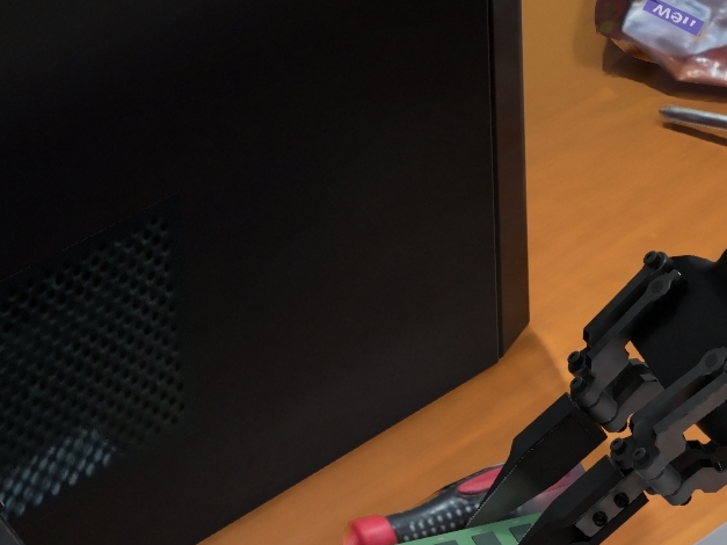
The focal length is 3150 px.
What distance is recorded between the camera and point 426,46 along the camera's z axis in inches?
53.89

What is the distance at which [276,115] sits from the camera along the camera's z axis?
4.304 feet

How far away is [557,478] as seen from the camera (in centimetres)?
114.0

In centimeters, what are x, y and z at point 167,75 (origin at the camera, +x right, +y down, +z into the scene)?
(-7.8, -7.8, 125.8)

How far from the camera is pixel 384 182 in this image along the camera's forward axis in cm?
137.5

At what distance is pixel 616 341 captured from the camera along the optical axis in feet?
3.689

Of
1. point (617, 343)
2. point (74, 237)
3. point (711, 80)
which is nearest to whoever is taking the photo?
point (617, 343)

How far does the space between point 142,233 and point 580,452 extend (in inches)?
9.08

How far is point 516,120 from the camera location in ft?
4.743

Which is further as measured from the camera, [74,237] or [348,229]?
[348,229]

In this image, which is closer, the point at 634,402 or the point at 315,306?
the point at 634,402

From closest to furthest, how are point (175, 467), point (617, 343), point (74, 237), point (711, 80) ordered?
point (617, 343) < point (74, 237) < point (175, 467) < point (711, 80)

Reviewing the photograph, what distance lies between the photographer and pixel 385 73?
1.354 meters

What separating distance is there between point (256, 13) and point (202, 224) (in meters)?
0.090

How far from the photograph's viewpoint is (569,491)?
110.2 centimetres

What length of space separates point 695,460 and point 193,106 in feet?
0.937

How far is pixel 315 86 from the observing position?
52.14 inches

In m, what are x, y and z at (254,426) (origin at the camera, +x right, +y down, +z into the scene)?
(-0.047, 0.066, 1.360)

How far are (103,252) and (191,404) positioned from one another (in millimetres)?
96

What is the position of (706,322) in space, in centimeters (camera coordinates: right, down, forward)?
(12.1, 1.8, 110.6)

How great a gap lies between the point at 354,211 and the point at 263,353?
74 millimetres

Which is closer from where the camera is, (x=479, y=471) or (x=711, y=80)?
(x=479, y=471)

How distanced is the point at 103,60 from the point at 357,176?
0.555ft
